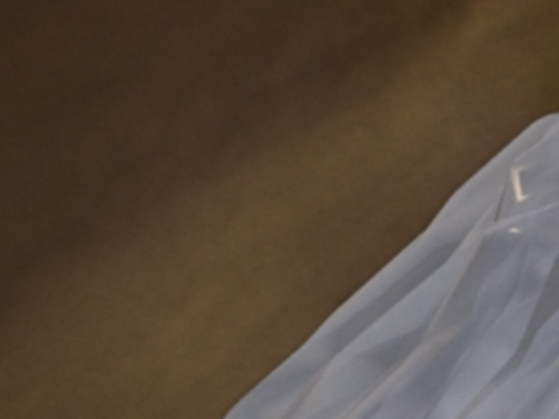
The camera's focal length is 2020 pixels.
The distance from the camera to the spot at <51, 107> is 17.8 cm.
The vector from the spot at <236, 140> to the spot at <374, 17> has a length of 1.9 cm.
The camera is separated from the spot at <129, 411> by 19.5 cm.
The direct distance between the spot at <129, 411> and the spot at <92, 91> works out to 3.3 cm.
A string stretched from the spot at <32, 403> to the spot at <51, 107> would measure 2.8 cm.
